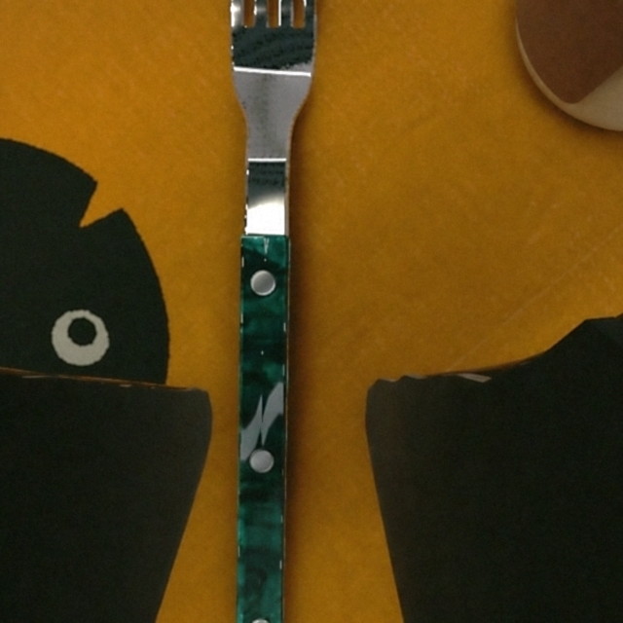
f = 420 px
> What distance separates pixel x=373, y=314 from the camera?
12.0 cm
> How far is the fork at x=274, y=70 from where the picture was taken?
11.8 cm
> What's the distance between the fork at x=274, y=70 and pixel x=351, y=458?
11.2 cm
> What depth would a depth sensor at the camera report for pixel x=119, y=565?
5.2 cm
